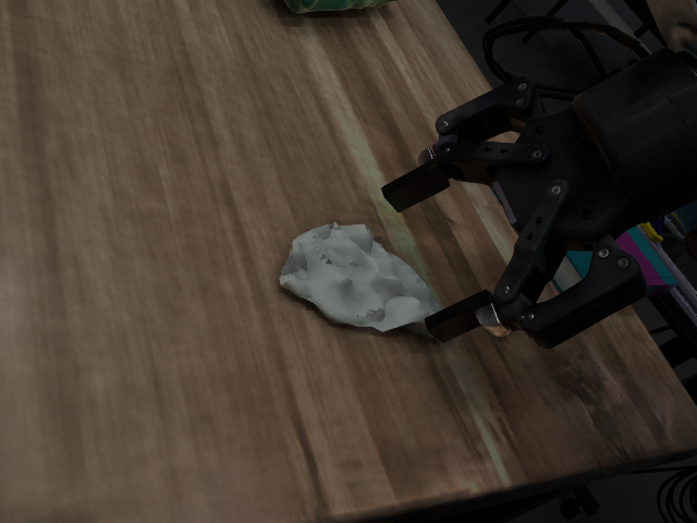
**Question:** Determine the distance from point (370, 429) to point (115, 56). (Unit: cm) No need to be exact.
**Answer:** I'd say 24 cm.

**Question:** Determine the distance from point (595, 252) to point (637, 72). (Unit: cm) No need to be exact.
**Answer:** I'd say 9 cm.

**Question:** Determine the distance from point (370, 384) to point (667, 12). (Unit: cm) No need to be exact.
**Answer:** I'd say 23 cm.

